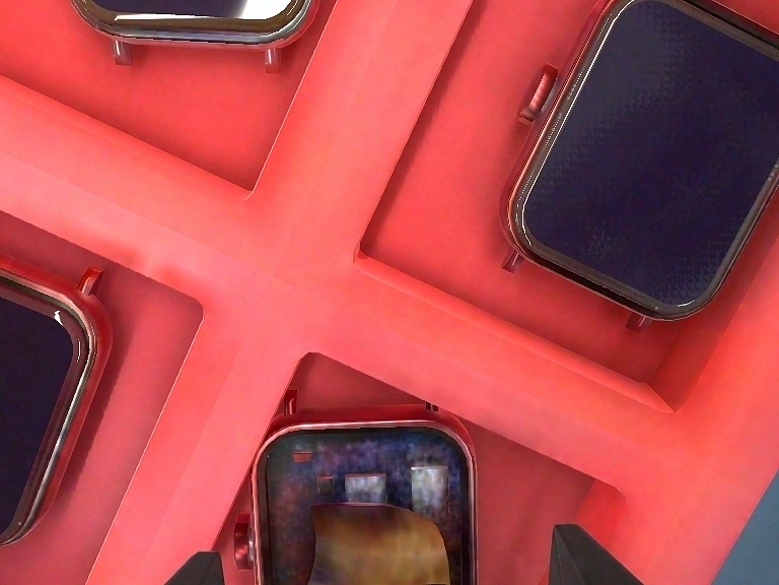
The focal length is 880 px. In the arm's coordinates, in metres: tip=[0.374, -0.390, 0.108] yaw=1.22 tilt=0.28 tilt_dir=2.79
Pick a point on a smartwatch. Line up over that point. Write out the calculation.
Smartwatch: at (625, 117)
Spot straight below the gripper: (386, 483)
Error right in the image ≈ 0.035 m
Error up in the image ≈ 0.056 m
Image right, in the arm's axes = (cos(yaw), sin(yaw)) = (cos(1.22), sin(1.22)) = (0.344, 0.939)
Image up, in the arm's axes = (-sin(yaw), cos(yaw)) = (-0.939, 0.344)
Move = error right · image right + error up · image up = 0.035 · (0.344, 0.939) + 0.056 · (-0.939, 0.344) = (-0.041, 0.052) m
Goal = tip + move = (0.374, -0.390) + (-0.041, 0.052) = (0.333, -0.338) m
Length of the move = √((-0.041)² + 0.052²) = 0.066 m
Lined up already (within 0.02 m)? 0.066 ≥ 0.02, so no
